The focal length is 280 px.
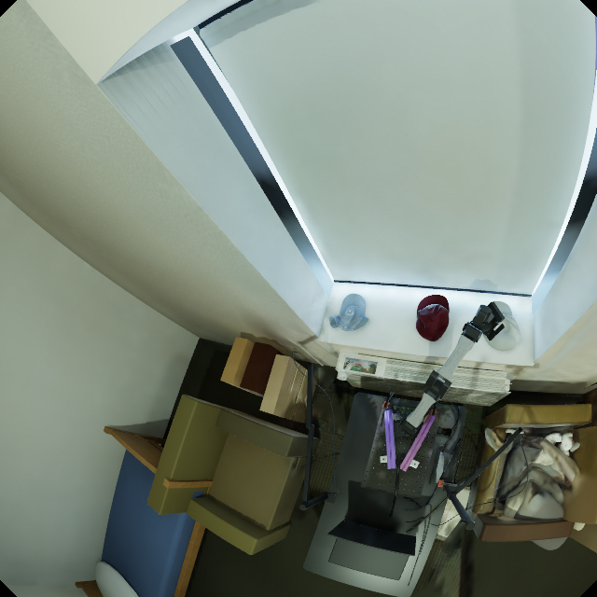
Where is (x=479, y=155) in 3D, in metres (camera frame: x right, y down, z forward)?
(0.593, -0.468, 0.708)

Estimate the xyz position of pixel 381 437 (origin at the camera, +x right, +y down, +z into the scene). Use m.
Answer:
(0.416, 0.691, 1.252)

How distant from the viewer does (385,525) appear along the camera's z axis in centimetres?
102.1

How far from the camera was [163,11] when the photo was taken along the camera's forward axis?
0.26 m

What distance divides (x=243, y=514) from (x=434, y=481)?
1.37 m

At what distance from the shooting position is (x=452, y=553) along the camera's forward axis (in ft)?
3.95

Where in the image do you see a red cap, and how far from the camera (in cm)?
(438, 310), 130.1 cm

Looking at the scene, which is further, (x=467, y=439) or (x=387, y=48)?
(x=467, y=439)

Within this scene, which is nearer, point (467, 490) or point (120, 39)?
point (120, 39)

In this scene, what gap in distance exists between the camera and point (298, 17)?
50.2cm

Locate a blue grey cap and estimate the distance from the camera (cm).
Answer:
(347, 320), 155.0 cm

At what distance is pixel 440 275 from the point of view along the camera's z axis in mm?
1347

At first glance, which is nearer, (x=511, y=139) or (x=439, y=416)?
(x=511, y=139)

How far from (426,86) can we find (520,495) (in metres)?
1.88

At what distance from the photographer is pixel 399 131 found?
2.495 feet

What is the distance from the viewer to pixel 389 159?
34.35 inches

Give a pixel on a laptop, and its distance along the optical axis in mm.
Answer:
[360, 547], 926 mm

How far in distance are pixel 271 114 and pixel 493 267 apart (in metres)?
1.18

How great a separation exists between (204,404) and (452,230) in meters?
1.80

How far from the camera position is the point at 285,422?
2251 mm
